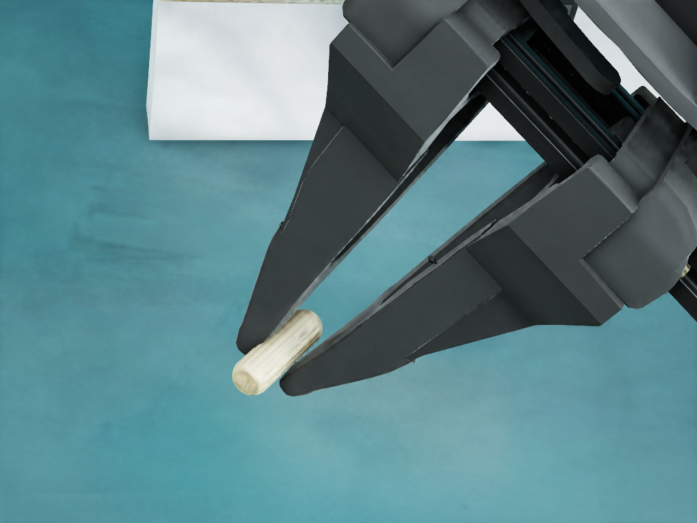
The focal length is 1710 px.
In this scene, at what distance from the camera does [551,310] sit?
0.313 metres

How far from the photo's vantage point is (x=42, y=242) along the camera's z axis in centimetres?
48.9

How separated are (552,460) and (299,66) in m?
0.141

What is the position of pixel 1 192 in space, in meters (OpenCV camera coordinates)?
(-0.102, -0.020, 0.500)

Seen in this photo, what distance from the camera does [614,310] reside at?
0.301m

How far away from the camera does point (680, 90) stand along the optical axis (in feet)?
0.924

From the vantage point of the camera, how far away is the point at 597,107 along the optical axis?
335 mm

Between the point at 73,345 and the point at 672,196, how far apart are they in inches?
8.49

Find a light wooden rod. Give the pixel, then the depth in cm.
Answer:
(282, 348), 34.9 cm

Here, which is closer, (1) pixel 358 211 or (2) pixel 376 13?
(2) pixel 376 13

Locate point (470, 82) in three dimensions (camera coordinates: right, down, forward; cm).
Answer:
(2.1, -3.1, 29.6)

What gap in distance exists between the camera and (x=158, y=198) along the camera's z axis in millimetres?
507

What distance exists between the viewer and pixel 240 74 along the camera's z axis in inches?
20.05

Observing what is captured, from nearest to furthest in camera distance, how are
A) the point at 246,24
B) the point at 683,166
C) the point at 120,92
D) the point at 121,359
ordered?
the point at 683,166, the point at 121,359, the point at 246,24, the point at 120,92

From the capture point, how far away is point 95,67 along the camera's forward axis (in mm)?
543

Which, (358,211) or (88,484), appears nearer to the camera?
(358,211)

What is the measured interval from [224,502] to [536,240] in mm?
163

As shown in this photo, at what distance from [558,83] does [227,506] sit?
17.2cm
